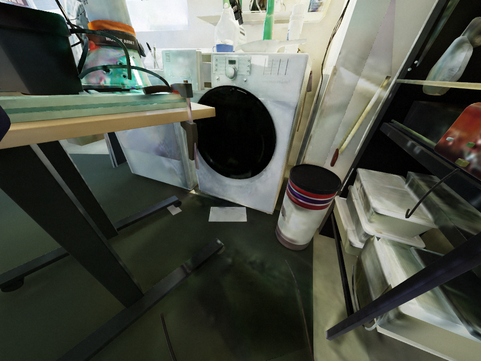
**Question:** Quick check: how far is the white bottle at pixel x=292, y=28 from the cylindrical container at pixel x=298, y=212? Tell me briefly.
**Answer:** Straight line: 998 millimeters.

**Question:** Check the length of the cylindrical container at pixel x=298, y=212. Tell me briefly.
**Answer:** I'd say 555 millimeters.

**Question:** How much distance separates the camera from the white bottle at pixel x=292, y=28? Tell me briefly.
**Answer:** 829 millimeters from the camera.

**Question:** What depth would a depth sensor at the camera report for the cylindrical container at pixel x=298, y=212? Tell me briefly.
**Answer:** About 829 millimeters from the camera.

